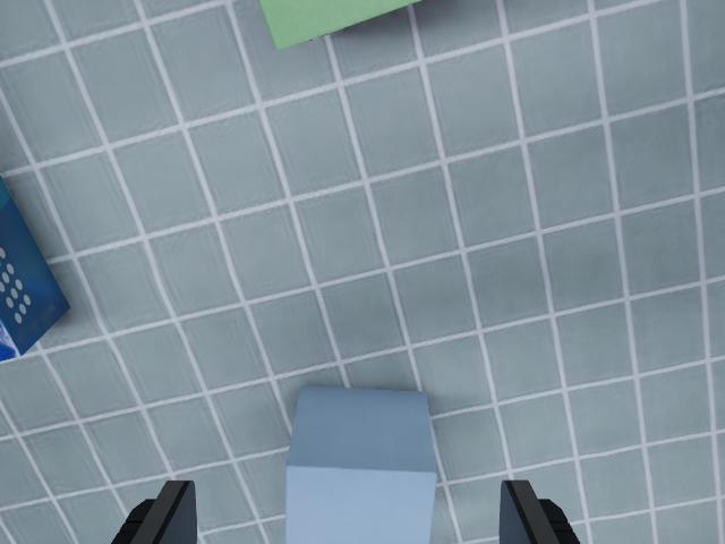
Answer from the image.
Tell me the distance between the camera and the spot at pixel 367,136. Report lengths in cm.
Approximately 31.7 centimeters

Report the depth value at the spot at pixel 312,337. Report lengths in cm.
Approximately 35.7 centimeters

The spot at pixel 554,468: less than 20 centimeters from camera?
No

I need the actual distance from the spot at pixel 658,8 to the spot at pixel 554,468, not the on-screen one. Report lengths in cm.
Approximately 25.3 centimeters

How far from the camera would you say the spot at pixel 723,448 is? Report lengths in cm.
Approximately 38.1 centimeters

Compute the depth of the spot at pixel 660,146 in camera coordinates. Report lengths in cm.
Approximately 31.5 centimeters

